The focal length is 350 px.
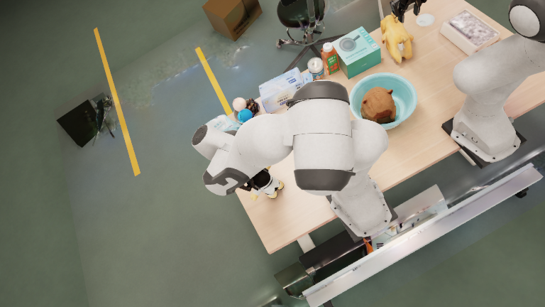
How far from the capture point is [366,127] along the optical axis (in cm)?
69.5

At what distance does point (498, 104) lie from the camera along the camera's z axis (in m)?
1.066

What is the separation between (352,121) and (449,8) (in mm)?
1180

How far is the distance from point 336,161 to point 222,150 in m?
0.430

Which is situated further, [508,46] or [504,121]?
[504,121]

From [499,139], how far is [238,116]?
95.6 cm

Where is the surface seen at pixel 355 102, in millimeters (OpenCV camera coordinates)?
(330, -201, 1405)

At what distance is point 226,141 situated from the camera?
98.2 cm

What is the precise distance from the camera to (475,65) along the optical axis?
0.936 metres

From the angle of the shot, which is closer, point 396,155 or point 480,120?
point 480,120

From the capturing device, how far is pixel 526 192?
5.926 ft

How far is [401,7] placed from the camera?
1193mm

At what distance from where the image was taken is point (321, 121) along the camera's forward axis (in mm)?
630

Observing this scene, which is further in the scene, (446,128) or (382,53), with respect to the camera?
(382,53)

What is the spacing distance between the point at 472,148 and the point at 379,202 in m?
0.386

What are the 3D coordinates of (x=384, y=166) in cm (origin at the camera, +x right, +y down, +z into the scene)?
(41.4, 4.9, 131.2)

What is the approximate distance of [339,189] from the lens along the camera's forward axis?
0.648 m
